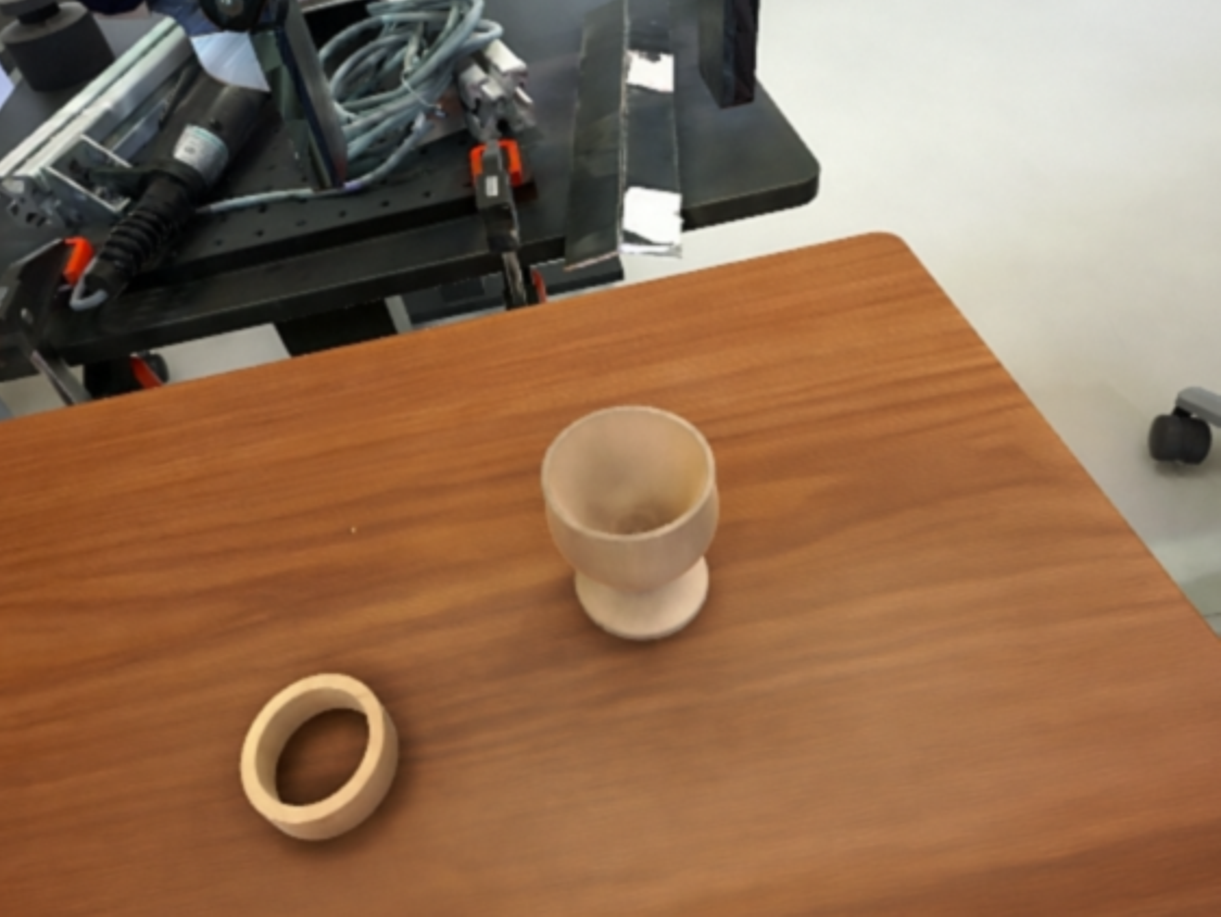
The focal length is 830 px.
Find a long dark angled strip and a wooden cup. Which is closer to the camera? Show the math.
Long dark angled strip: pixel (637, 129), depth ~ 49.0 cm
Wooden cup: pixel (637, 546), depth ~ 20.7 cm
Depths: 20.7 < 49.0
Closer: wooden cup
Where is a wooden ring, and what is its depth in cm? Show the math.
Location: (274, 722)
Opposite edges: (267, 704), (373, 810)
Size in the image = sqrt((373 - 267)**2 + (810 - 704)**2) = 150 px
Actual size ~ 4.3 cm
Depth = focal length * actual size / size in the image = 830 * 4.3 / 150 = 23.8 cm
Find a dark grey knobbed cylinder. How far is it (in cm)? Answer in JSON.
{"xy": [70, 55], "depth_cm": 72.3}
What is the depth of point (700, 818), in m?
0.21
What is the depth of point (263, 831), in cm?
22.9
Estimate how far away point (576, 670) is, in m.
0.25
